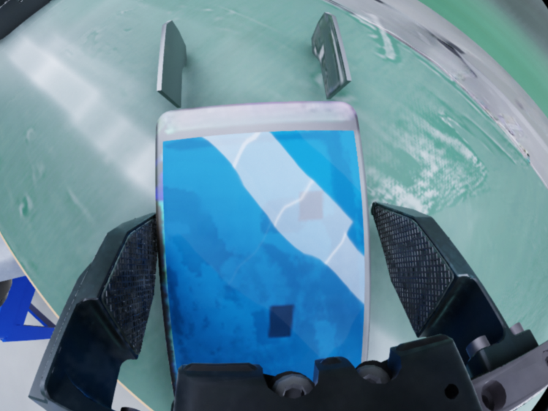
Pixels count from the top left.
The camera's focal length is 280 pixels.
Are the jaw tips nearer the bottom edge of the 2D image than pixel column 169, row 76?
Yes.
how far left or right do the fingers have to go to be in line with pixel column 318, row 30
My estimate is 3.2 centimetres to the right.
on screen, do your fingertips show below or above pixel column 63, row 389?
The fingertips appear above pixel column 63, row 389 in the picture.
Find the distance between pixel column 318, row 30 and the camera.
About 12.4 centimetres.
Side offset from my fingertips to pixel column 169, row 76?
4.0 centimetres to the left to line up with pixel column 169, row 76.
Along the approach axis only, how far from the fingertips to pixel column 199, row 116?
1.3 centimetres in the pointing direction.
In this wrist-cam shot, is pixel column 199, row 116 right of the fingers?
no
